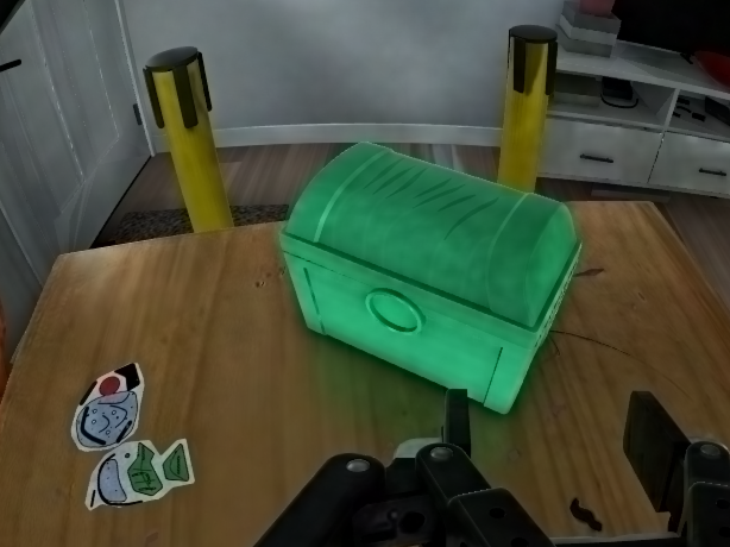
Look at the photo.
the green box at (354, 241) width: 13.1 cm
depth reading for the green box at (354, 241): 23.9 cm
